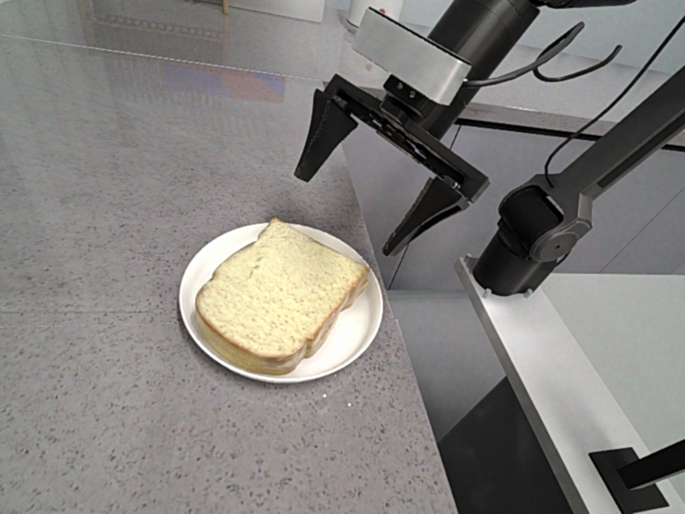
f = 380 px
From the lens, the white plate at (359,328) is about 14 inches away.
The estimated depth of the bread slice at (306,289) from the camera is 13 inches.
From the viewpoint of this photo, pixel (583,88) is 45 inches away.
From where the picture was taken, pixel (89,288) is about 13 inches away.
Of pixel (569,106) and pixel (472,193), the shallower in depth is pixel (472,193).
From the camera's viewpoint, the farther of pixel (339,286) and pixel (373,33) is pixel (339,286).
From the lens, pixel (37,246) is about 14 inches away.
